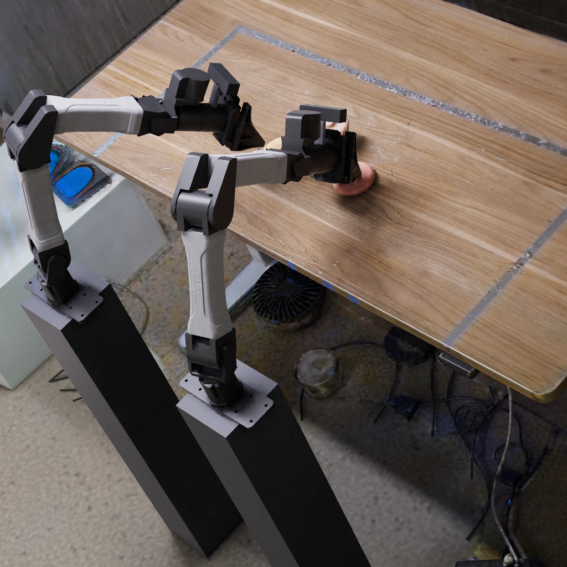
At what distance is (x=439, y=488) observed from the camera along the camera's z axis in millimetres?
3610

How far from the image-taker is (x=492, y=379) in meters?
3.772

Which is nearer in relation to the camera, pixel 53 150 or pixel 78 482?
pixel 78 482

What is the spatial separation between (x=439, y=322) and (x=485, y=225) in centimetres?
23.9

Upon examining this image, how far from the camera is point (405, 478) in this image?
3657 millimetres

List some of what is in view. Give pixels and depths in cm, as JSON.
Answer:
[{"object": "short cylinder", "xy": [318, 372], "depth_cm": 386.7}]

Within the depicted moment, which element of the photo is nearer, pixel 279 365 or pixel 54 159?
pixel 279 365

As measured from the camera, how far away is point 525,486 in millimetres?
3538

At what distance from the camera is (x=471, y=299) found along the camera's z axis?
279.3cm

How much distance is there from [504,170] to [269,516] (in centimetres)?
80.1

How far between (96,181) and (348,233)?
139.6 cm

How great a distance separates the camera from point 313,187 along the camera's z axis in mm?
3121

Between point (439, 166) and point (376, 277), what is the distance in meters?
0.294

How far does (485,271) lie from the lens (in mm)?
2827

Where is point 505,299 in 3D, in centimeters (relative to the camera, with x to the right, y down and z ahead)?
(39.7, 2.9, 276.7)

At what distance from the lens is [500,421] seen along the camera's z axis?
3681 mm

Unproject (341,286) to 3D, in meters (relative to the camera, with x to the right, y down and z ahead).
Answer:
(0.109, 0.006, 2.914)

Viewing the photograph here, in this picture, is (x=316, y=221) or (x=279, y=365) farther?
(x=279, y=365)
